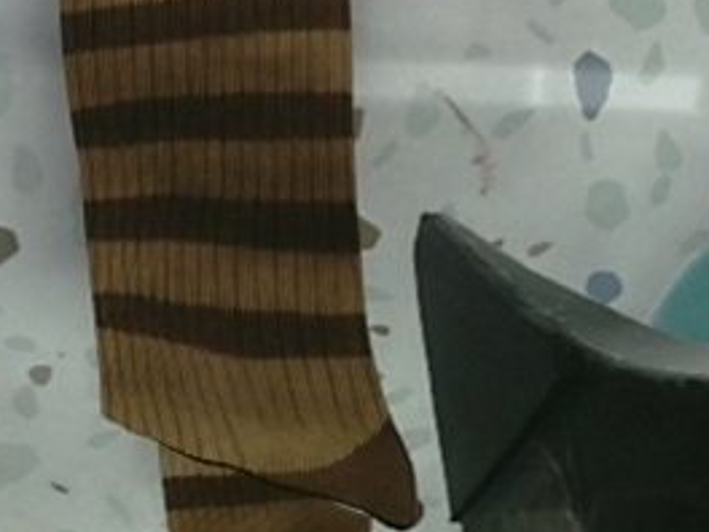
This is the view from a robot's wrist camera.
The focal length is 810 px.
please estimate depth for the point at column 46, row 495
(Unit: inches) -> Estimated at 12 in.
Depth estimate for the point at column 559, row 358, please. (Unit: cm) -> About 9 cm from the camera.
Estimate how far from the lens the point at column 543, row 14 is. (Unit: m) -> That's 0.22 m.
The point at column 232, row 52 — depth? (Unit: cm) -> I'd say 17 cm.
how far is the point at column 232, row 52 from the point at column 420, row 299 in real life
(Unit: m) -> Around 0.07 m.
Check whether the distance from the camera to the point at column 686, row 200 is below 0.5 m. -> Yes
